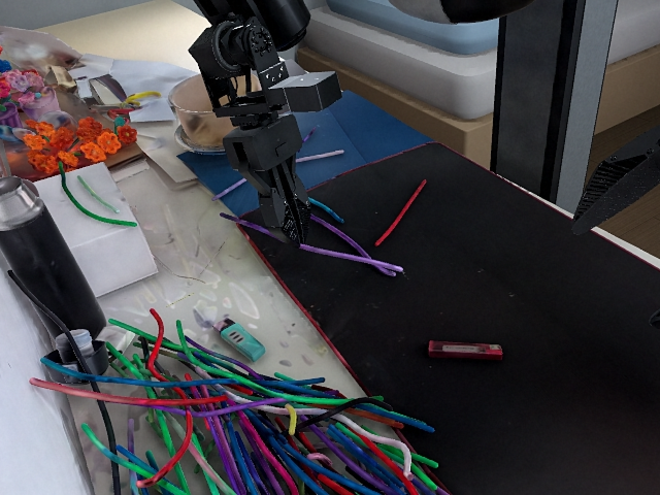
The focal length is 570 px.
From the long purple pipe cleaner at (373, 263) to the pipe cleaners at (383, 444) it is 24 centimeters.
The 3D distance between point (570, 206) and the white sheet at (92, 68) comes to 126 centimeters.
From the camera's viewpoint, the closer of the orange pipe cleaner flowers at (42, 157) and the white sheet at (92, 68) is the orange pipe cleaner flowers.
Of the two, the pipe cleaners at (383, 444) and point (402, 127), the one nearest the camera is the pipe cleaners at (383, 444).
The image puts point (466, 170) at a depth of 95 centimeters.
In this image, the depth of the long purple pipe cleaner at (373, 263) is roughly 72 centimeters.
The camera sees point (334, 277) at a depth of 77 centimeters.
